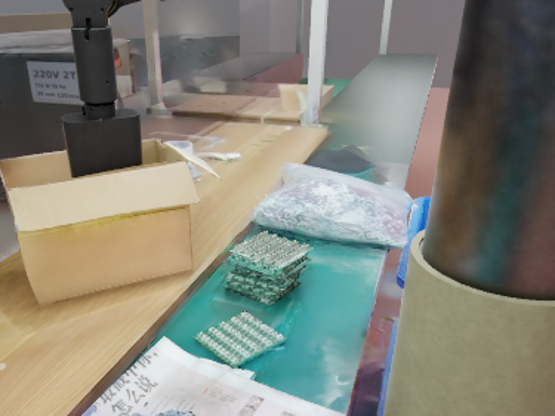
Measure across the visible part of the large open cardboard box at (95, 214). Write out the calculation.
Real size ≈ 23.1 cm
Opposite edges: (16, 234), (196, 190)
Size in the image = sqrt((196 - 16)^2 + (234 - 190)^2) = 185 px
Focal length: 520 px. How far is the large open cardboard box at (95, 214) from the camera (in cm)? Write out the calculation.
Depth = focal length * real size / size in the image = 520 * 23.1 / 185 = 64.9 cm
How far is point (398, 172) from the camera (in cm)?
124.6
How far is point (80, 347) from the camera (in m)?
0.619
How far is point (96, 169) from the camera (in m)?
0.676
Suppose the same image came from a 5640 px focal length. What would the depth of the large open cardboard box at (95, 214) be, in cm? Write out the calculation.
Depth = focal length * real size / size in the image = 5640 * 23.1 / 185 = 704.2 cm
